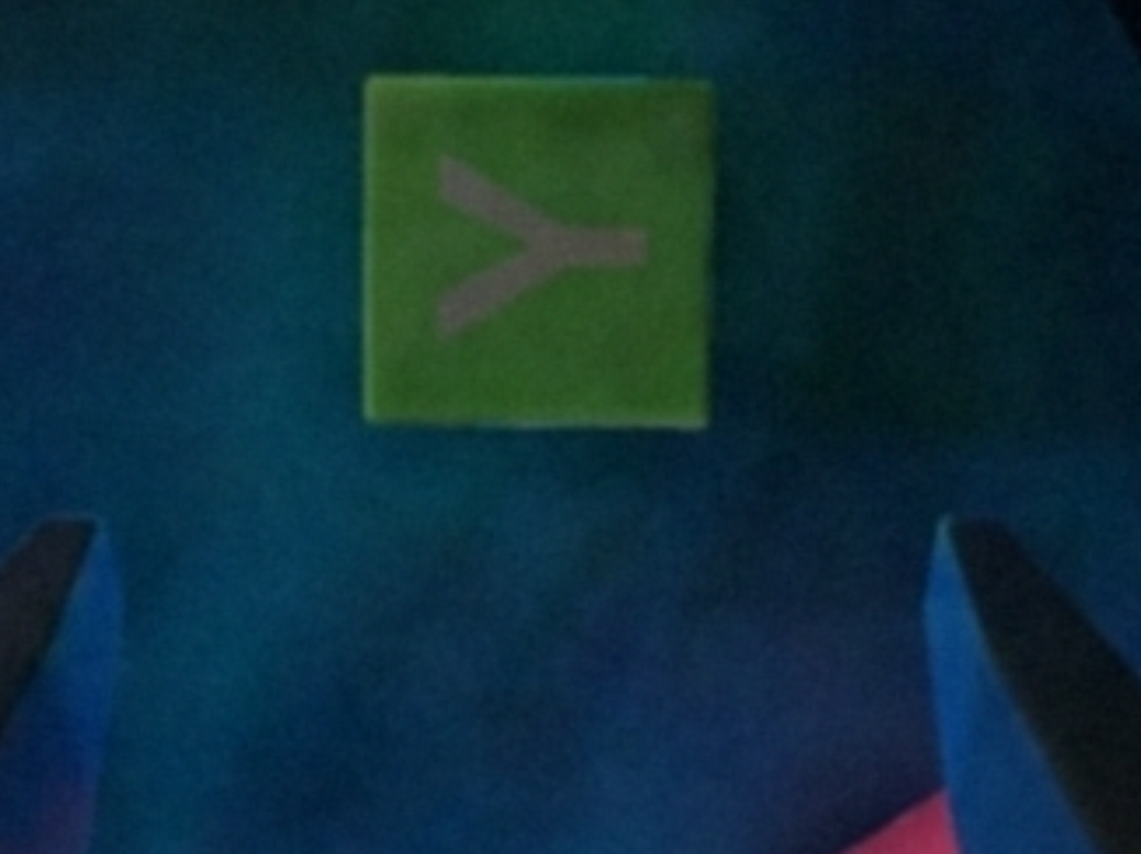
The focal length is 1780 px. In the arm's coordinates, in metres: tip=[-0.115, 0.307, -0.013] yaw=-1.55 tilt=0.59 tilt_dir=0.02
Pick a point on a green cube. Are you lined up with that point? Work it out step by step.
Green cube: at (540, 302)
Going straight down, the gripper lands at: (529, 442)
Error right in the image ≈ 0.000 m
Error up in the image ≈ 0.017 m
Image right, in the arm's axes = (cos(yaw), sin(yaw)) = (cos(-1.55), sin(-1.55)) = (0.021, -1.000)
Image up, in the arm's axes = (-sin(yaw), cos(yaw)) = (1.000, 0.021)
Move = error right * image right + error up * image up = 0.000 * (0.021, -1.000) + 0.017 * (1.000, 0.021) = (0.017, 0.000) m
Goal = tip + move = (-0.115, 0.307) + (0.017, 0.000) = (-0.098, 0.307) m
Length of the move = sqrt(0.017^2 + 0.000^2) = 0.017 m
Lined up (within 0.02 m)? 0.017 < 0.02, so yes
